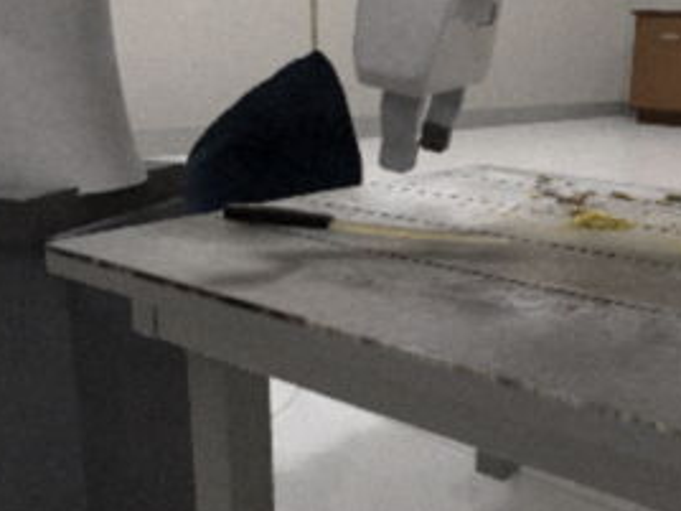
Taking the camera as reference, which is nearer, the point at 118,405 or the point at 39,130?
the point at 39,130

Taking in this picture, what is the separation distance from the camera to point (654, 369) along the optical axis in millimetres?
305

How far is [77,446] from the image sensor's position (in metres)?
0.573

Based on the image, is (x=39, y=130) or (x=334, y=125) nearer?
(x=39, y=130)

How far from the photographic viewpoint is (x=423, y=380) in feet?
1.092

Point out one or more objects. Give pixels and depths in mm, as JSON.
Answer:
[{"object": "kitchen knife", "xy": [329, 222], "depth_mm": 539}]

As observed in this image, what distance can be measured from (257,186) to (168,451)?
65.4 centimetres

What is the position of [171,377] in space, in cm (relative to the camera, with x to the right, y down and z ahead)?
(-12.5, 9.4, 66.4)

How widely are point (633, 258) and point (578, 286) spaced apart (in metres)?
0.076

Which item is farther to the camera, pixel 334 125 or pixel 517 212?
pixel 334 125

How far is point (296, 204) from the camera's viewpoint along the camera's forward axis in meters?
0.631

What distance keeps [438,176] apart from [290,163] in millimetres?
524

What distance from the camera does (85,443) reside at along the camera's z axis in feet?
1.885

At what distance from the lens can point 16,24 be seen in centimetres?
54.0

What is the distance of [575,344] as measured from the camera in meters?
0.334

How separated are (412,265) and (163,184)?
26.2 centimetres

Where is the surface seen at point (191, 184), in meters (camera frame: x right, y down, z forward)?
(-0.212, -0.106, 1.282)

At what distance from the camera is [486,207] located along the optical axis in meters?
0.621
